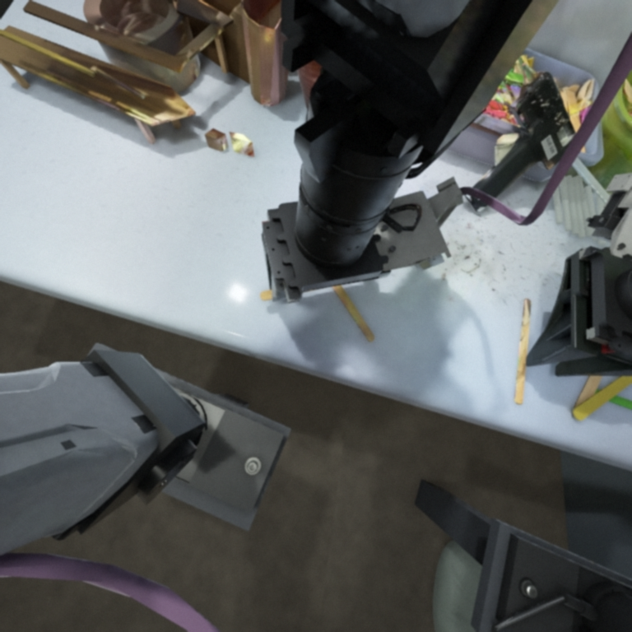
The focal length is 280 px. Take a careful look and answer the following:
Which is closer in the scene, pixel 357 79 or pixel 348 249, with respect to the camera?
pixel 357 79

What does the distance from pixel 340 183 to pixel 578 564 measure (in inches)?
16.67

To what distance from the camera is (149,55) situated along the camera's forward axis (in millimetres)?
319

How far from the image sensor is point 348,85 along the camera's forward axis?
10.9 centimetres

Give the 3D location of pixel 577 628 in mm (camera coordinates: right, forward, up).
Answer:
(243, 262, -291)

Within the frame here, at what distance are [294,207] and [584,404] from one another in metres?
0.392

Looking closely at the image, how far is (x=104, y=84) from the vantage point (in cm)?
33.7

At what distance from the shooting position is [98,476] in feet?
0.378

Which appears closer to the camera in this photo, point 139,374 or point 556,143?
point 139,374

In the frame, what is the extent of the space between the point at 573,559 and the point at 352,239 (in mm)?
395

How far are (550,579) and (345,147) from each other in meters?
0.415

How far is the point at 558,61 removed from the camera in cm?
38.3

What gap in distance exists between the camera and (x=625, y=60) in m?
0.099

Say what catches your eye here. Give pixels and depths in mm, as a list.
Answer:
- yellow popsicle stick [587,405]: 326 mm
- golden-brown rack [123,84]: 301 mm
- black hot glue gun [549,131]: 313 mm
- long marbled stick [518,377]: 332 mm

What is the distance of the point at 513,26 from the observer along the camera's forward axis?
0.227 ft

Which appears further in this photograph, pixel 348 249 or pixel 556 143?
pixel 556 143

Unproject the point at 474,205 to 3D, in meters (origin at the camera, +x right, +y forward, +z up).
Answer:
(0.212, 0.376, 0.148)

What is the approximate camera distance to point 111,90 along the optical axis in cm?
33.5
